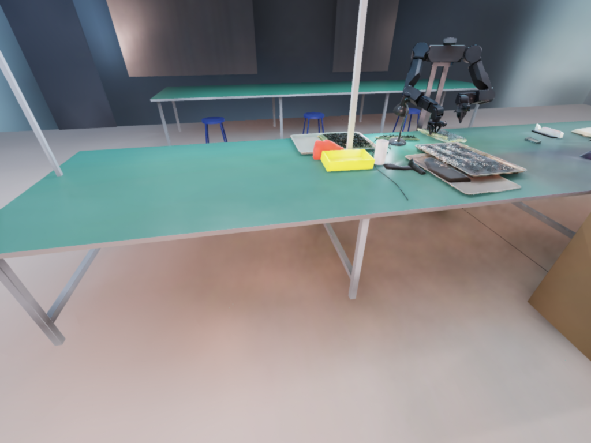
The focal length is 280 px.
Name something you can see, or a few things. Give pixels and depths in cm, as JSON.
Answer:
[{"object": "yellow crate", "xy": [342, 164], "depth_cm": 170.3}, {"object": "shallow tray", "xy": [513, 165], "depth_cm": 171.8}, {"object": "white cup", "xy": [381, 155], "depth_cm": 175.8}]

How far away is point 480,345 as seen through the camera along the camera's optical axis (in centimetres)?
154.0

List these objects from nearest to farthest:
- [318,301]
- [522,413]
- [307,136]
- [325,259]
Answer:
[522,413] → [318,301] → [325,259] → [307,136]

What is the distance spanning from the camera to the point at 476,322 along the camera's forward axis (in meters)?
1.661

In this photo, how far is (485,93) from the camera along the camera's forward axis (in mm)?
2256

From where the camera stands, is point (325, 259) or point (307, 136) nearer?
point (325, 259)

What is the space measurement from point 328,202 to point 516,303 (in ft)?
4.806

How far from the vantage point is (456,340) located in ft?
5.140

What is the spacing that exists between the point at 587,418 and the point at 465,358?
49.3 centimetres

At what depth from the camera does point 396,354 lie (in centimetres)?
149.6

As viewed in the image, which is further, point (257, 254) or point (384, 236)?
point (384, 236)

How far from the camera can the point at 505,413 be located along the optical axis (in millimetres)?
1259

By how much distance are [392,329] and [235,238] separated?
1.405 metres

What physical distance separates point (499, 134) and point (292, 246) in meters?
2.011

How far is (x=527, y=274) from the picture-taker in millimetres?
2000

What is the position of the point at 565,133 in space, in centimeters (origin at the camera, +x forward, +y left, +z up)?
(238.0, -233.2, 76.1)

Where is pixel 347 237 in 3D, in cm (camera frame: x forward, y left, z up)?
(236.9, -44.4, -14.2)

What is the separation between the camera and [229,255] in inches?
85.98
